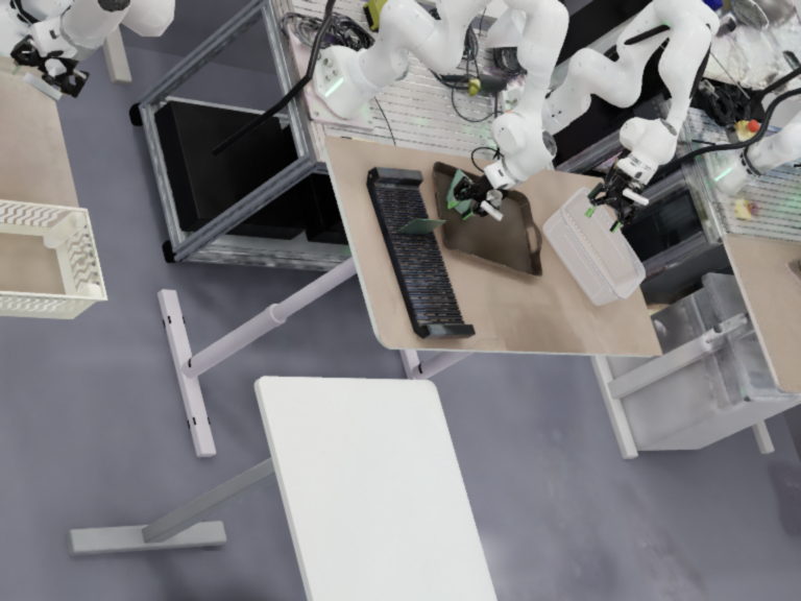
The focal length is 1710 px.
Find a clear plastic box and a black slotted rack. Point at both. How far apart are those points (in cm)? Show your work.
Clear plastic box: at (568, 236), depth ≈ 492.3 cm
Black slotted rack: at (405, 185), depth ≈ 457.2 cm
Difference across the image ≈ 48.9 cm
Depth difference = 492.3 − 457.2 = 35.1 cm
Total distance = √(difference across the image² + depth difference²) = √(48.9² + 35.1²) = 60.2 cm
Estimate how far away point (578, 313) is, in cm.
493.6
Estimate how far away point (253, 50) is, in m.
5.848
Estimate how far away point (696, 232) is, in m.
6.154
